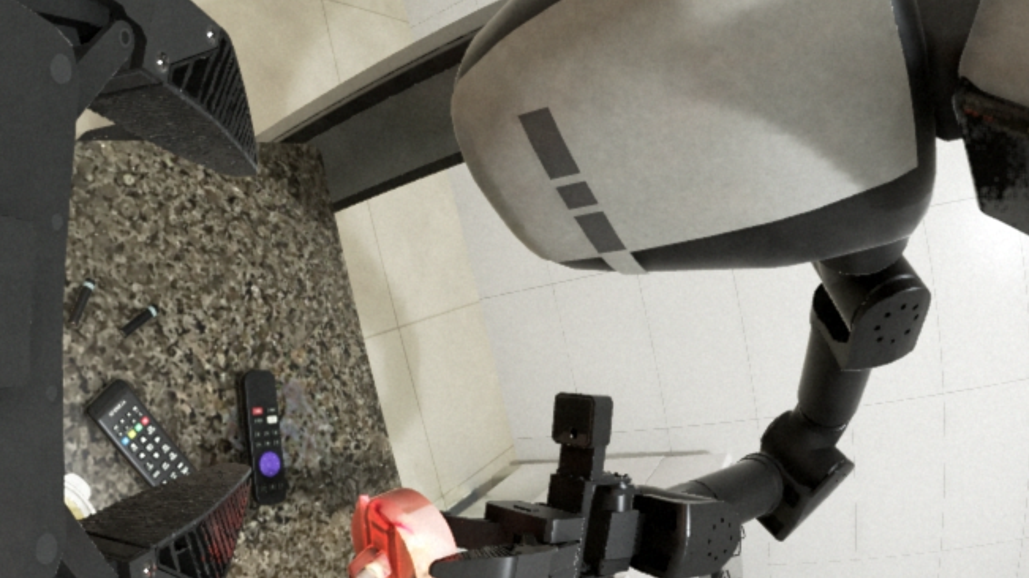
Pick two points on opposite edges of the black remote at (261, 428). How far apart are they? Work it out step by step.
Actual span ~ 13.5 cm
Edge pixels: (255, 369), (269, 505)
Span in the image = sqrt((269 - 255)**2 + (505 - 369)**2) = 137 px
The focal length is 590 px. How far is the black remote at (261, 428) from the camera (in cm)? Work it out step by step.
Distance = focal length * actual span / span in the image = 590 * 13.5 / 137 = 58.1 cm
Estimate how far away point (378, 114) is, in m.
0.686
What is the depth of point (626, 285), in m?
1.929
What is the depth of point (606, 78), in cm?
32.9
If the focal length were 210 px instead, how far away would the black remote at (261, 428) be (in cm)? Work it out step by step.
Distance = focal length * actual span / span in the image = 210 * 13.5 / 137 = 20.7 cm
